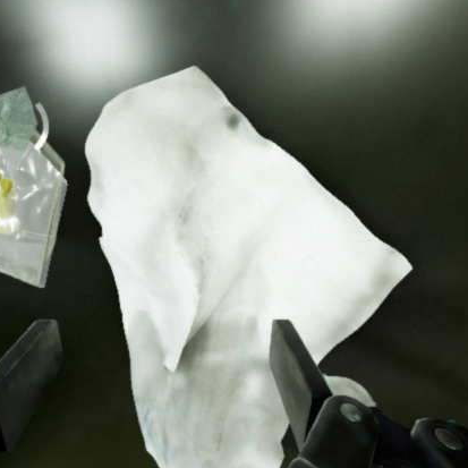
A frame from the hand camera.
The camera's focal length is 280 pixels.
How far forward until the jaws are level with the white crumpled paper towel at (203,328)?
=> 0.7 cm.
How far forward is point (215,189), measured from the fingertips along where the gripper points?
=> 2.1 cm.
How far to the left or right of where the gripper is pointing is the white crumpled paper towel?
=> Right by 1.7 cm.
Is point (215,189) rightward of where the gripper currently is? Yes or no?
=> Yes.
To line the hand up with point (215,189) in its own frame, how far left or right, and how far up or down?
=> Right by 2.2 cm / up by 5.5 cm.
